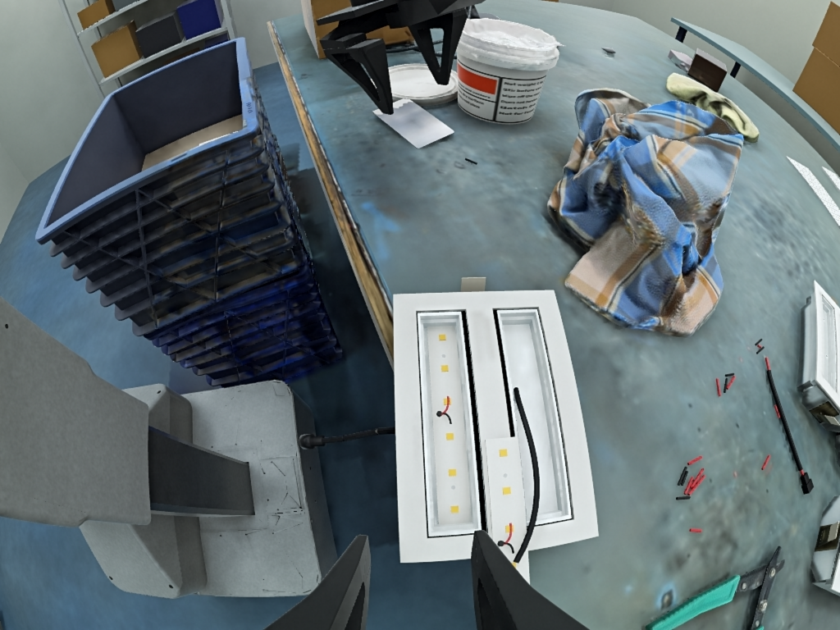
How far am I from the white led strip at (510, 502), measured at the fingertips? roughly 3.2 inches
How far am I from the green wire stripper pliers, measured at the fingertips? roughly 8.4 inches
How far am I from the spot at pixel (579, 195), measured at the fingertips? roughly 11.3 inches
